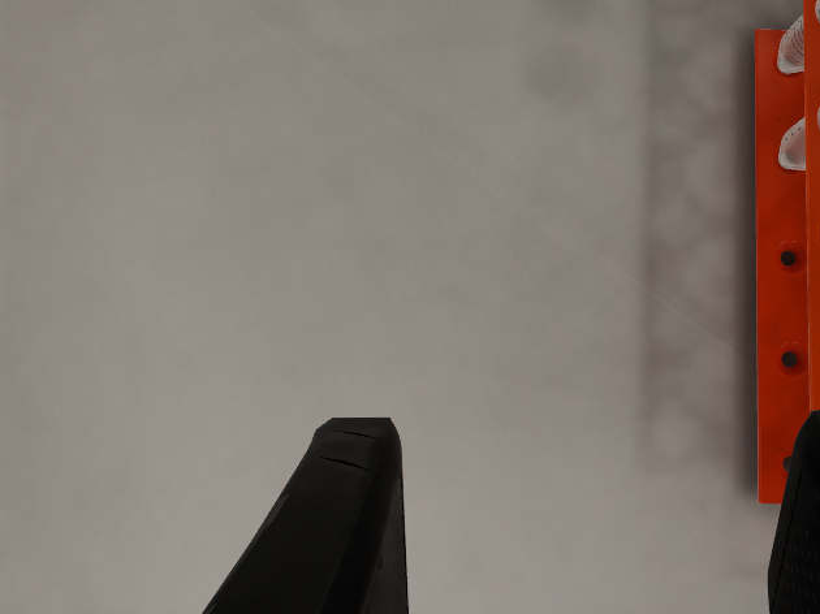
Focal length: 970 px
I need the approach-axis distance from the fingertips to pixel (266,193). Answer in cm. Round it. About 25 cm along the axis.
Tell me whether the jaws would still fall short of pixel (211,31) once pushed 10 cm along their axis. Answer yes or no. Yes.
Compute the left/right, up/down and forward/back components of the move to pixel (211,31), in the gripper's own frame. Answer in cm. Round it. Go 11 cm to the left, 5 cm down and 29 cm forward.
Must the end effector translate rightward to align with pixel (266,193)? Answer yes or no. No.
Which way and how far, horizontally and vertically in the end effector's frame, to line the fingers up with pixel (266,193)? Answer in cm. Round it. The in-plane displacement from the gripper axis to pixel (266,193) amounts to 9 cm to the left and 10 cm down.
